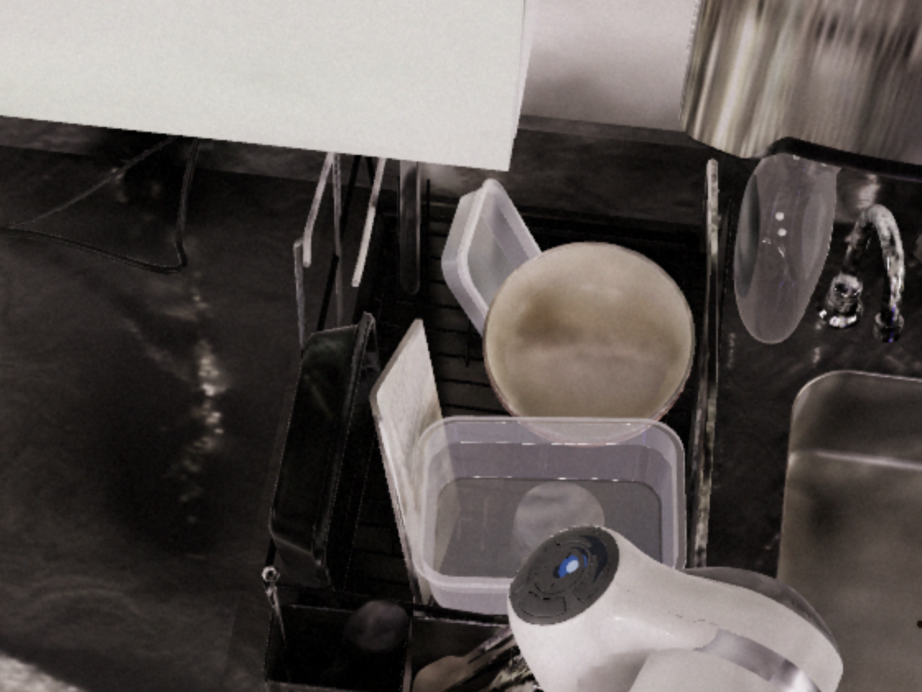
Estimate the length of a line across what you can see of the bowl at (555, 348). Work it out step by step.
True span ~ 14.7 cm
Edges: (484, 327), (694, 332)
Span in pixels = sqrt((694 - 484)**2 + (332 - 327)**2) = 210 px
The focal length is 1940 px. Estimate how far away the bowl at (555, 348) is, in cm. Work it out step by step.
Distance = focal length * true span / span in pixels = 1940 * 14.7 / 210 = 135.8 cm
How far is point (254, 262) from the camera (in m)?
1.651
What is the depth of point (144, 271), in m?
1.659
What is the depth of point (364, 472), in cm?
146.4
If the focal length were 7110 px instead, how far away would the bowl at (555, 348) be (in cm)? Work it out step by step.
Distance = focal length * true span / span in pixels = 7110 * 14.7 / 210 = 497.7 cm
